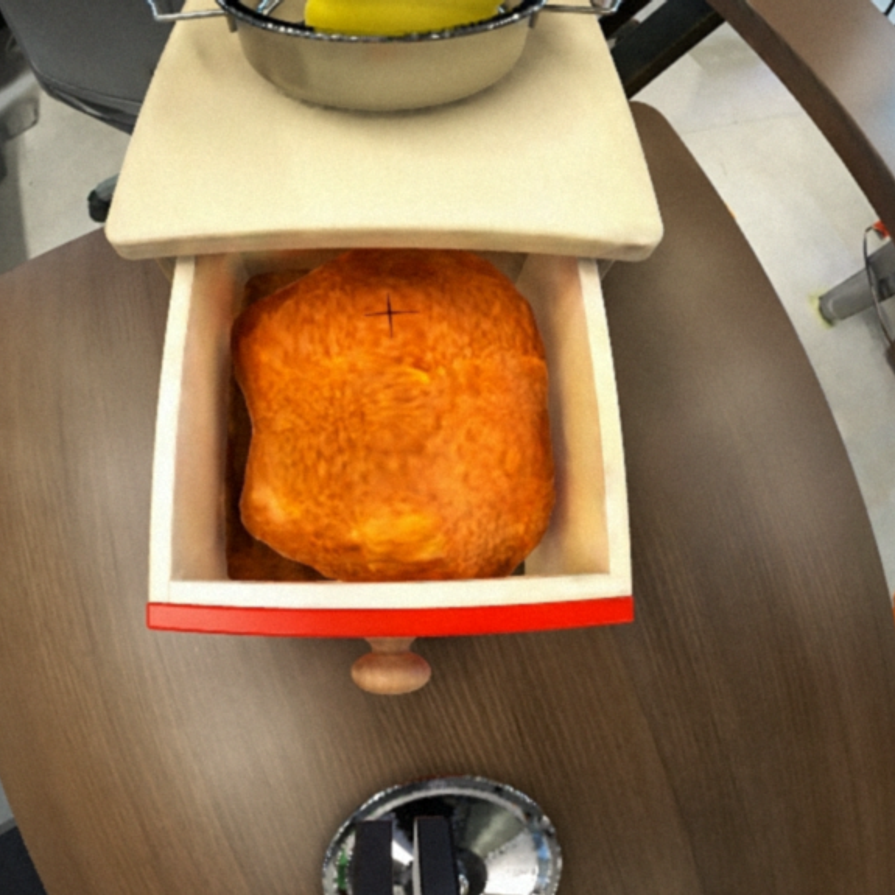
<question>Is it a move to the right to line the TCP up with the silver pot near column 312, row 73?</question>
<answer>Nope</answer>
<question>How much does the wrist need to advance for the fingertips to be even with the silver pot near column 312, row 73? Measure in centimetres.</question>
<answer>Approx. 6.6cm.</answer>
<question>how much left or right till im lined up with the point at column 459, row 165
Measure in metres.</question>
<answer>Around 0.015m to the right.</answer>
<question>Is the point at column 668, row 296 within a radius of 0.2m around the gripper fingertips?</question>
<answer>Nope</answer>
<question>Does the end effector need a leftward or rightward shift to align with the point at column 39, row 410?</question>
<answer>The answer is left.</answer>
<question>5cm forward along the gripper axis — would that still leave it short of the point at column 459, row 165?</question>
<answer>Yep</answer>
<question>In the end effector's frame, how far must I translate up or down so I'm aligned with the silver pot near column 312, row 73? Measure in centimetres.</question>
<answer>Go 17.1cm up.</answer>
